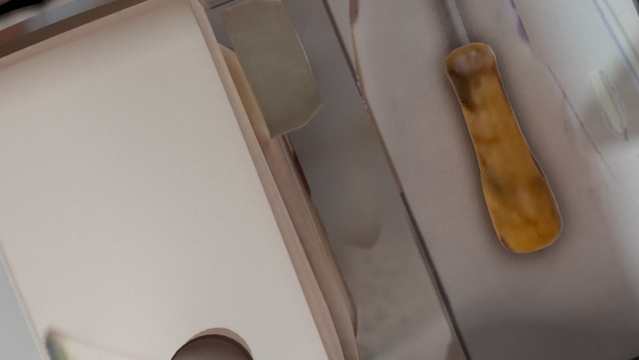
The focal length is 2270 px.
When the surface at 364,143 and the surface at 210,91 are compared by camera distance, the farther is the surface at 364,143.
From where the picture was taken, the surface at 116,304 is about 654 mm away.
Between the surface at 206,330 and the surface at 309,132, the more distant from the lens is the surface at 309,132.
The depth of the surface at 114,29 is 656 mm.
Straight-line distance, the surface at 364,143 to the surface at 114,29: 230 mm.
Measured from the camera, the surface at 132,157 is 655 mm away.
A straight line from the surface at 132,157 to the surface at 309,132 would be 222 mm long.
